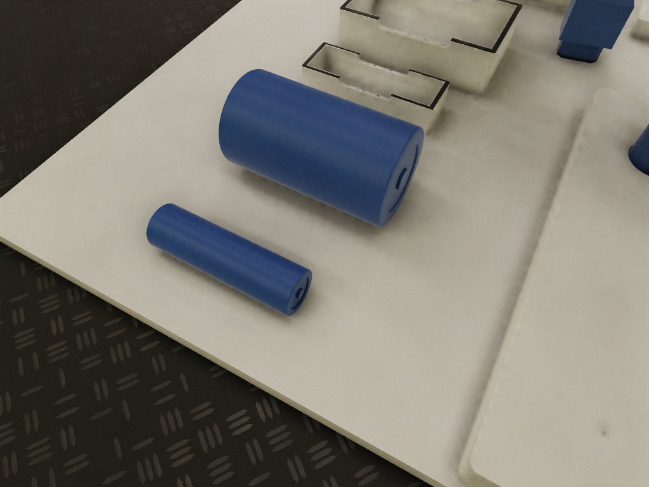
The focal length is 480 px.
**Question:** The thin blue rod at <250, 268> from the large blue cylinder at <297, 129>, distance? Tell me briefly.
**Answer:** Around 4.3 centimetres.

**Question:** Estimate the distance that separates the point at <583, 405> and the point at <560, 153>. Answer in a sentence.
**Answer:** They're about 10.0 centimetres apart.

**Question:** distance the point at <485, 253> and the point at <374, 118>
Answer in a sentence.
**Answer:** The distance is about 5.5 centimetres.

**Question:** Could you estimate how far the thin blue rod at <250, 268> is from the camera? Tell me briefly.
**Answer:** Maybe 13.1 centimetres.

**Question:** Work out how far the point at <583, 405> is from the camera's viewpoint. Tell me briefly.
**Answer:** 11.1 centimetres from the camera.

